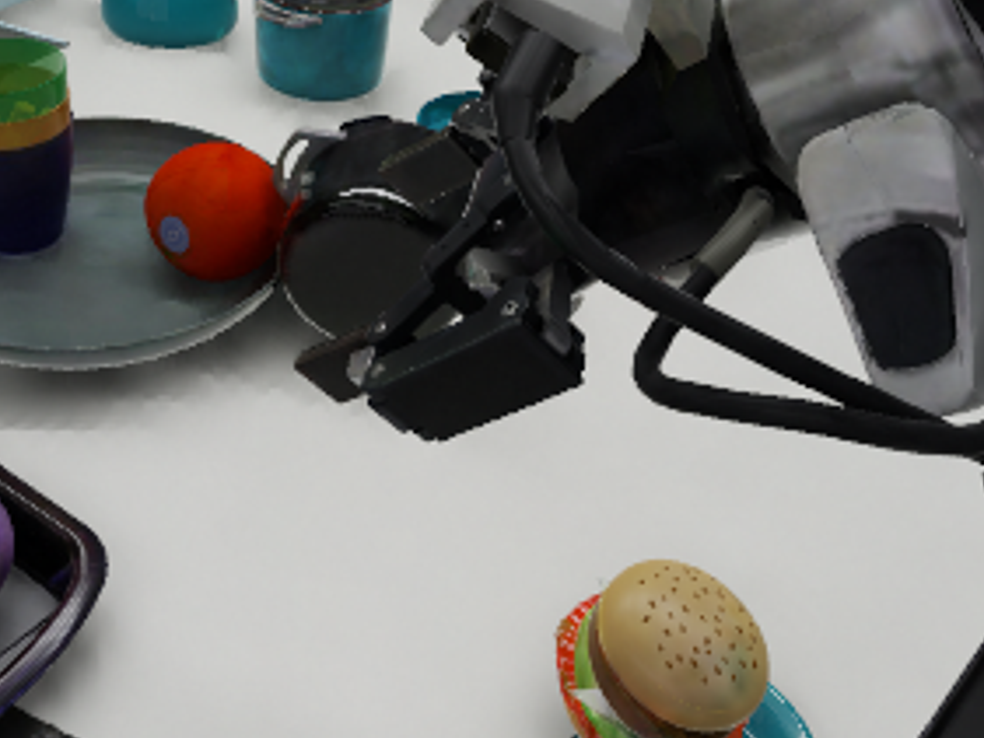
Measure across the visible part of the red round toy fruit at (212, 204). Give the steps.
Real size ~ 8.0 cm
Opposite edges: (185, 150), (246, 272)
Apparent size = sqrt((246 - 185)**2 + (272 - 150)**2) = 136 px
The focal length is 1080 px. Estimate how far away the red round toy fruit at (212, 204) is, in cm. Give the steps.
Depth = focal length * real size / apparent size = 1080 * 8.0 / 136 = 63.5 cm
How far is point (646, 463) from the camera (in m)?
0.572
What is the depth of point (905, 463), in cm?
59.3
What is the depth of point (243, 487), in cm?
52.8
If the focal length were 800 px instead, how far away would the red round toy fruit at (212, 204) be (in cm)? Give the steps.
Depth = focal length * real size / apparent size = 800 * 8.0 / 136 = 47.1 cm
